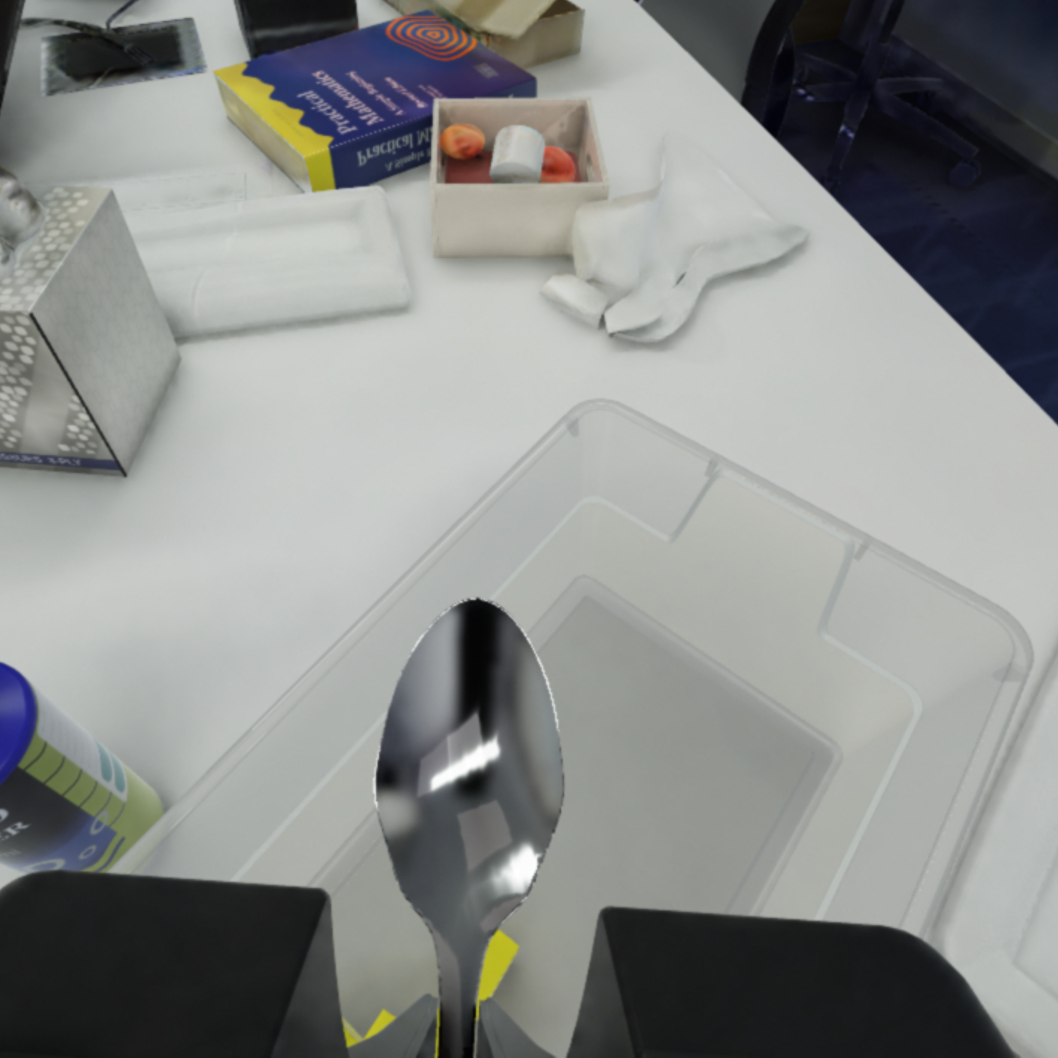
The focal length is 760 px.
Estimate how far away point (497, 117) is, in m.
0.642
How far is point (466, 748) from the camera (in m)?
0.164
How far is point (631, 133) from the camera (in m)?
0.719
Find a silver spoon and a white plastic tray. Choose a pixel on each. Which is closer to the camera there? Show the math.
Silver spoon: at (503, 805), depth ≈ 15.9 cm
White plastic tray: at (208, 261), depth ≈ 57.2 cm
Compare the depths: 15.9 < 57.2
Closer: silver spoon
